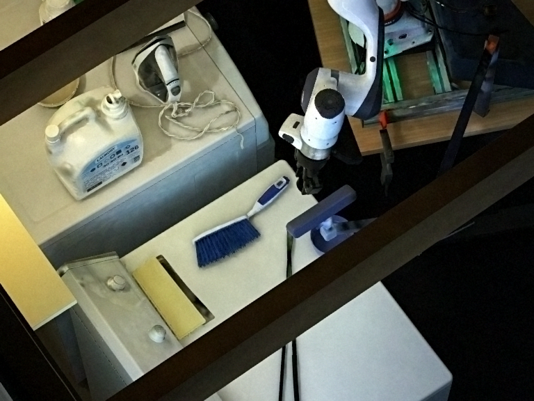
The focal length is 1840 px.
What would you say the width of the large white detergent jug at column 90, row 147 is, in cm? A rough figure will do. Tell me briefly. Something like 23 centimeters.
